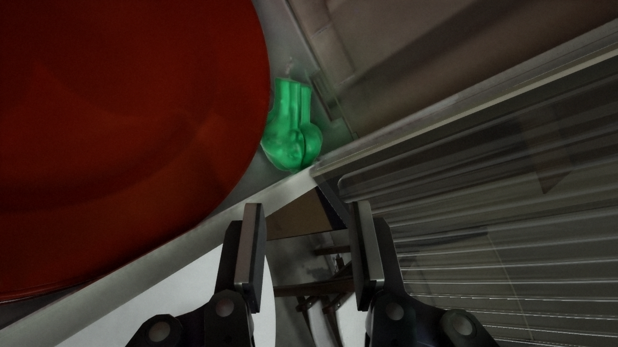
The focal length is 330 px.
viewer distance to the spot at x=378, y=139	7.2 inches
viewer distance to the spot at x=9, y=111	6.0 inches
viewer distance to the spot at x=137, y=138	7.3 inches
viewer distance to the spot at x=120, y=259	5.7 inches
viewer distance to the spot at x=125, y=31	7.7 inches
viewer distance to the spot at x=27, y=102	6.2 inches
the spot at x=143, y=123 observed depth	7.4 inches
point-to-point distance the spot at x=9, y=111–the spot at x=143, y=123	2.2 inches
